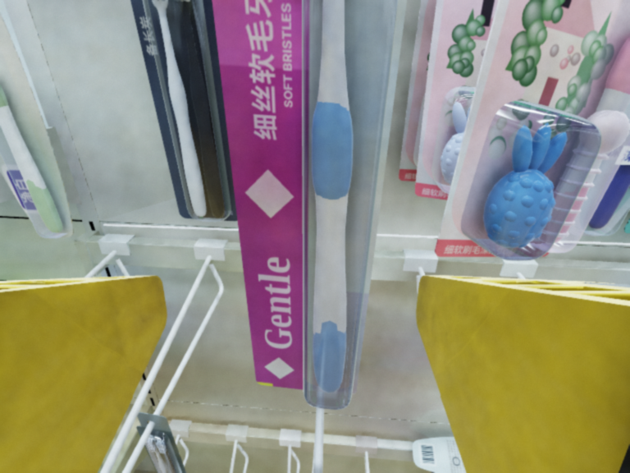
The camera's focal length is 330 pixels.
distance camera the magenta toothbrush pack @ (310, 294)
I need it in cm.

I'd say 10.6 centimeters.

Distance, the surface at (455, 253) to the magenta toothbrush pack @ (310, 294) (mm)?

I get 90 millimeters.

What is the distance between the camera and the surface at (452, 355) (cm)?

About 7.0 centimeters from the camera.

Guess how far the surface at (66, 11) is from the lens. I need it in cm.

The surface at (66, 11) sits about 27.0 centimeters away.

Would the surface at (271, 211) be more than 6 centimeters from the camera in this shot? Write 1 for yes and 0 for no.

1

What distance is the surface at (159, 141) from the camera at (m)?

Approximately 0.316 meters.

